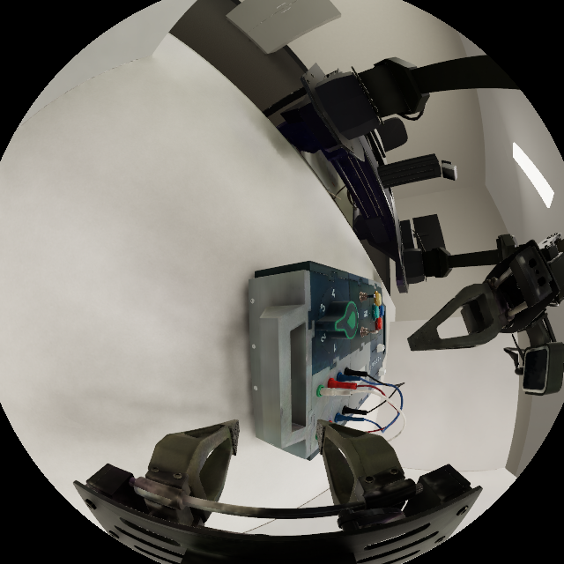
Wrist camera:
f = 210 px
Q: Can you tell how far pixel (92,328) is from the camera?
A: ~111 millimetres.
Q: Can you tell how far pixel (396,100) is from the camera?
A: ~216 millimetres.
Q: Can you tell how far pixel (256,459) is from the camera?
A: ~212 millimetres.
Q: Can you tell how far pixel (259,402) is from the camera?
A: ~212 millimetres.
